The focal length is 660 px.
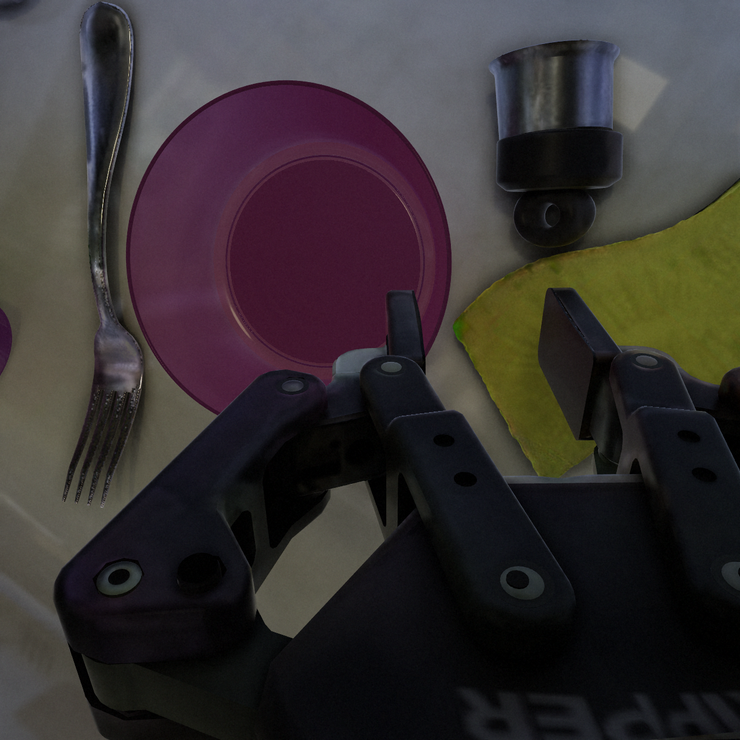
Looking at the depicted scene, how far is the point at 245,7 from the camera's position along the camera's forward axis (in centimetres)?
26.4

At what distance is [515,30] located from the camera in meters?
0.239

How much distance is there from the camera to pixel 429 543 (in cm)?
8.7

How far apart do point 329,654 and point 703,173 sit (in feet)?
0.733

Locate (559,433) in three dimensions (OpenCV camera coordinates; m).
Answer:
(0.068, 0.023, 0.235)

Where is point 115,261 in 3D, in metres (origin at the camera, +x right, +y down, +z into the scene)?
(-0.115, -0.049, 0.297)

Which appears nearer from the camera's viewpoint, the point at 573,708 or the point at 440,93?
the point at 573,708

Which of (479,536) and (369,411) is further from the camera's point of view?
(369,411)

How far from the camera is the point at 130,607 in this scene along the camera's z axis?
0.247 ft

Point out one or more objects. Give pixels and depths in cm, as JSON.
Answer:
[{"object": "small cylinder", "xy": [574, 130], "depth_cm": 20.7}, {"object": "silver fork", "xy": [114, 82], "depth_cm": 27.8}]

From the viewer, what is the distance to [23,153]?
0.301m

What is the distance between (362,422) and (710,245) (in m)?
0.153

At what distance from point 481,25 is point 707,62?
79 mm

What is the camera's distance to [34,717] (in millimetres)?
279

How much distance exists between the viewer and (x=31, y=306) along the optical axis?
0.312 m

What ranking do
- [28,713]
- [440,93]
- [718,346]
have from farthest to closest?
1. [28,713]
2. [440,93]
3. [718,346]

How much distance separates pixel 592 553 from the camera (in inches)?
3.35

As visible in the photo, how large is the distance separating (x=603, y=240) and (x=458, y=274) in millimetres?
55
